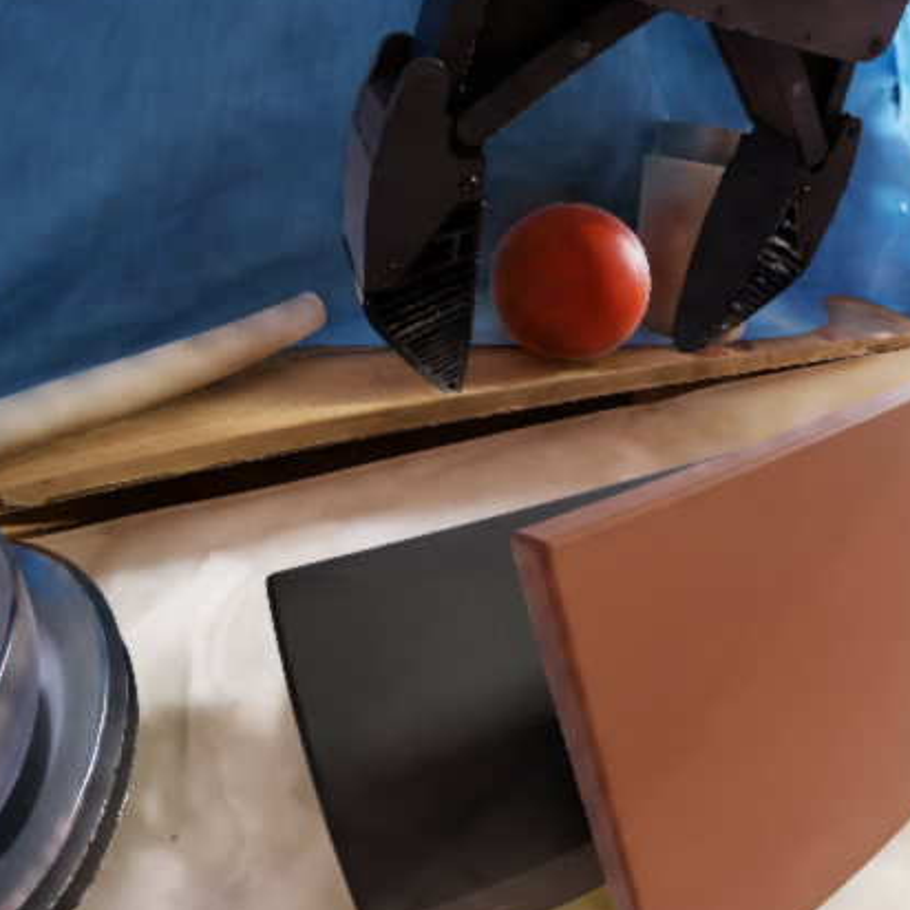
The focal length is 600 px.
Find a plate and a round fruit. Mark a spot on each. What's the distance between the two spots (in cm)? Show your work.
Plate: at (36, 908), depth ≈ 7.0 cm
Round fruit: at (564, 268), depth ≈ 22.8 cm
Gap in the image plane ≈ 20.8 cm
Depth gap = 22.8 − 7.0 = 15.8 cm
Distance = √(gap in the image plane² + depth gap²) = √(20.8² + 15.8²) = 26.1 cm
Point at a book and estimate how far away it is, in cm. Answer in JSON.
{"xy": [871, 639], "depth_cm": 11.5}
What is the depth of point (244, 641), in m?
0.194
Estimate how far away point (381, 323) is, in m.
0.131
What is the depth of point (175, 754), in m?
0.148
